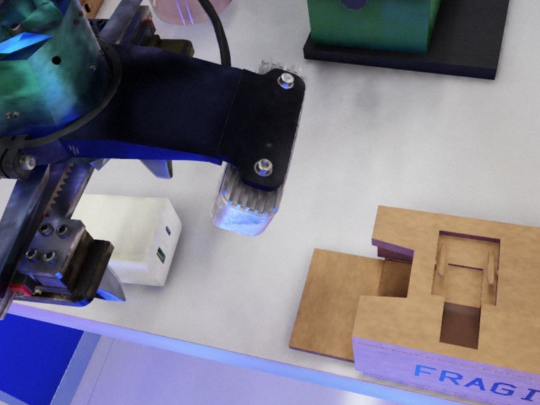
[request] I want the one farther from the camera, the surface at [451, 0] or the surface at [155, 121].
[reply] surface at [451, 0]
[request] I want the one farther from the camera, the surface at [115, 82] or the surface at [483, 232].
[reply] surface at [483, 232]
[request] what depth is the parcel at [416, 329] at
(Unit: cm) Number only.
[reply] 23.2
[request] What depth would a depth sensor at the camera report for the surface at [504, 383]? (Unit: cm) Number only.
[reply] 23.2
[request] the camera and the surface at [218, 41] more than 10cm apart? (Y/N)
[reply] Y
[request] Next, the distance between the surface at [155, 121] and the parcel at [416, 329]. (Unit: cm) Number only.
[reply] 13.6
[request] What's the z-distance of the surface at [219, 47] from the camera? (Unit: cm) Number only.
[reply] 23.9
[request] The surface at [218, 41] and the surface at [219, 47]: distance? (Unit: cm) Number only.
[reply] 0.3
